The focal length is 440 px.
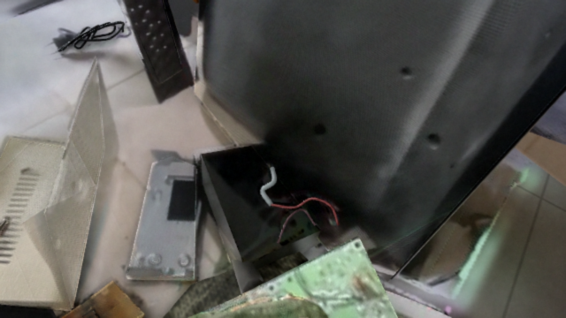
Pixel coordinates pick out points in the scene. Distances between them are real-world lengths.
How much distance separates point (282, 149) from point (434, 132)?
0.23 meters

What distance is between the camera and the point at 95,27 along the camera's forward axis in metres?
0.78

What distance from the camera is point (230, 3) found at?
527 mm

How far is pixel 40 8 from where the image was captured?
0.83 meters

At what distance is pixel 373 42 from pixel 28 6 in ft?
2.42

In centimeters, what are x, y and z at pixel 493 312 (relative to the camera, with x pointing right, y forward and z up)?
(27.3, 56.9, -19.9)

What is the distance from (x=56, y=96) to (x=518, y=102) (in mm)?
657

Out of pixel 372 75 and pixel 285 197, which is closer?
pixel 372 75

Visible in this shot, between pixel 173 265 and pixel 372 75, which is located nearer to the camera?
pixel 372 75

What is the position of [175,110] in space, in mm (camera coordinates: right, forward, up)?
(-175, 713, 78)

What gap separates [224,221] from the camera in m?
0.54

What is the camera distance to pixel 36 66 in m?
0.73

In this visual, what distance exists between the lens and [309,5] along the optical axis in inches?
16.56

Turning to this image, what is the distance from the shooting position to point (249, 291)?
1.210 ft

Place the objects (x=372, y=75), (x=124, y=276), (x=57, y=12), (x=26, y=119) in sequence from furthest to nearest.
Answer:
(x=57, y=12), (x=26, y=119), (x=124, y=276), (x=372, y=75)

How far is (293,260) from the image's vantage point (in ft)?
1.80

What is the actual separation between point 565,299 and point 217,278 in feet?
1.54
